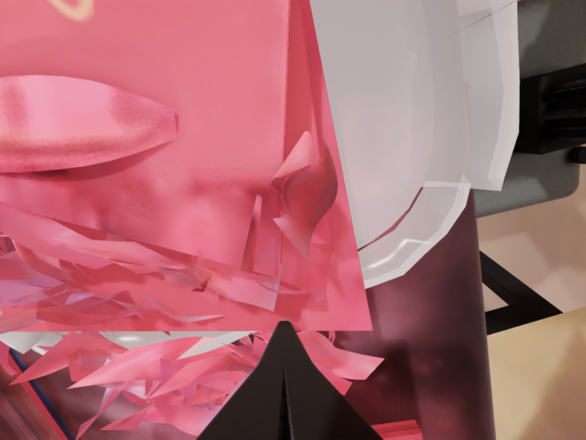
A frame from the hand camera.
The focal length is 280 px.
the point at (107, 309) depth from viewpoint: 10.0 cm
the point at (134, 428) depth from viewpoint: 9.6 cm
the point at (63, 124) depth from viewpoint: 6.6 cm
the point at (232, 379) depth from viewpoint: 12.5 cm
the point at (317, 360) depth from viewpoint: 12.3 cm
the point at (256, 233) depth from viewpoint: 7.6 cm
